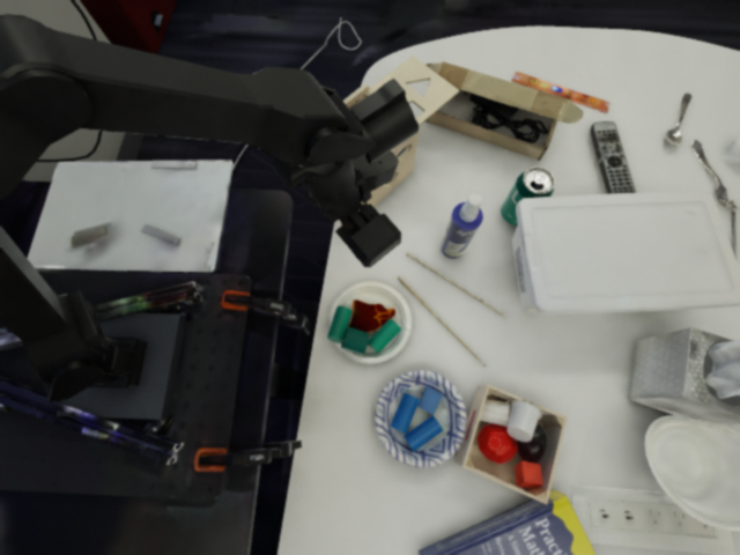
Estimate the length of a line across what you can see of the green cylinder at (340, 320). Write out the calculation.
Actual size ≈ 6.6 cm
Edge pixels: (334, 342), (345, 306)
Apparent size = √((345 - 334)² + (342 - 306)²) = 38 px
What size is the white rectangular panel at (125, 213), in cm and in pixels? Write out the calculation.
Actual size ≈ 30.3 cm
Edge pixels: (41, 211), (225, 217)
Apparent size = √((225 - 41)² + (217 - 211)²) = 184 px
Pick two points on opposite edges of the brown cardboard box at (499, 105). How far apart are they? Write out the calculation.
Actual size ≈ 13.1 cm
Edge pixels: (488, 143), (507, 81)
Apparent size = √((507 - 488)² + (143 - 81)²) = 65 px
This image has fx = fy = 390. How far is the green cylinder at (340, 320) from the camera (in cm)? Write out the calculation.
Distance from the camera = focal length · actual size / apparent size = 390 · 6.6 / 38 = 67.7 cm
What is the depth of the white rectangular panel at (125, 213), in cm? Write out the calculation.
Distance from the camera = focal length · actual size / apparent size = 390 · 30.3 / 184 = 64.2 cm
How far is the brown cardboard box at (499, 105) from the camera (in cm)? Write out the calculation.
Distance from the camera = focal length · actual size / apparent size = 390 · 13.1 / 65 = 78.6 cm
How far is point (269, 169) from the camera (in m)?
1.708
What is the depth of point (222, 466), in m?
0.504
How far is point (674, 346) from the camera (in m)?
0.600
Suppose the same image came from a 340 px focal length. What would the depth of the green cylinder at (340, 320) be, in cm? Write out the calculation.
Distance from the camera = focal length · actual size / apparent size = 340 · 6.6 / 38 = 59.1 cm
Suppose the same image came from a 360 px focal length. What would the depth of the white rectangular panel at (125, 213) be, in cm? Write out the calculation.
Distance from the camera = focal length · actual size / apparent size = 360 · 30.3 / 184 = 59.3 cm
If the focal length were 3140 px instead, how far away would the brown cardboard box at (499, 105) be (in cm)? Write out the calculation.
Distance from the camera = focal length · actual size / apparent size = 3140 · 13.1 / 65 = 632.8 cm
